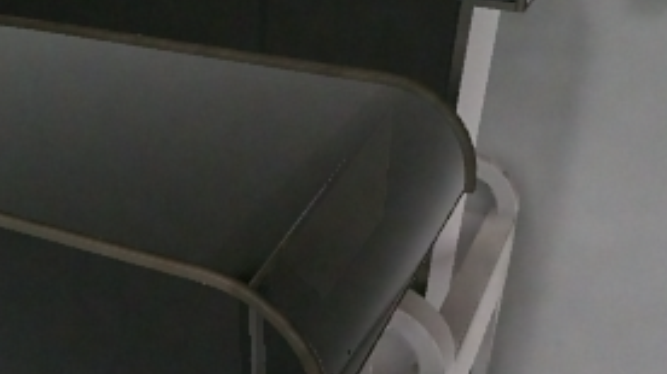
closer to viewer point (460, 37) vs point (566, 276)	point (460, 37)
point (653, 129) distance to camera	9.9 inches
range to point (508, 92)	10.4 inches
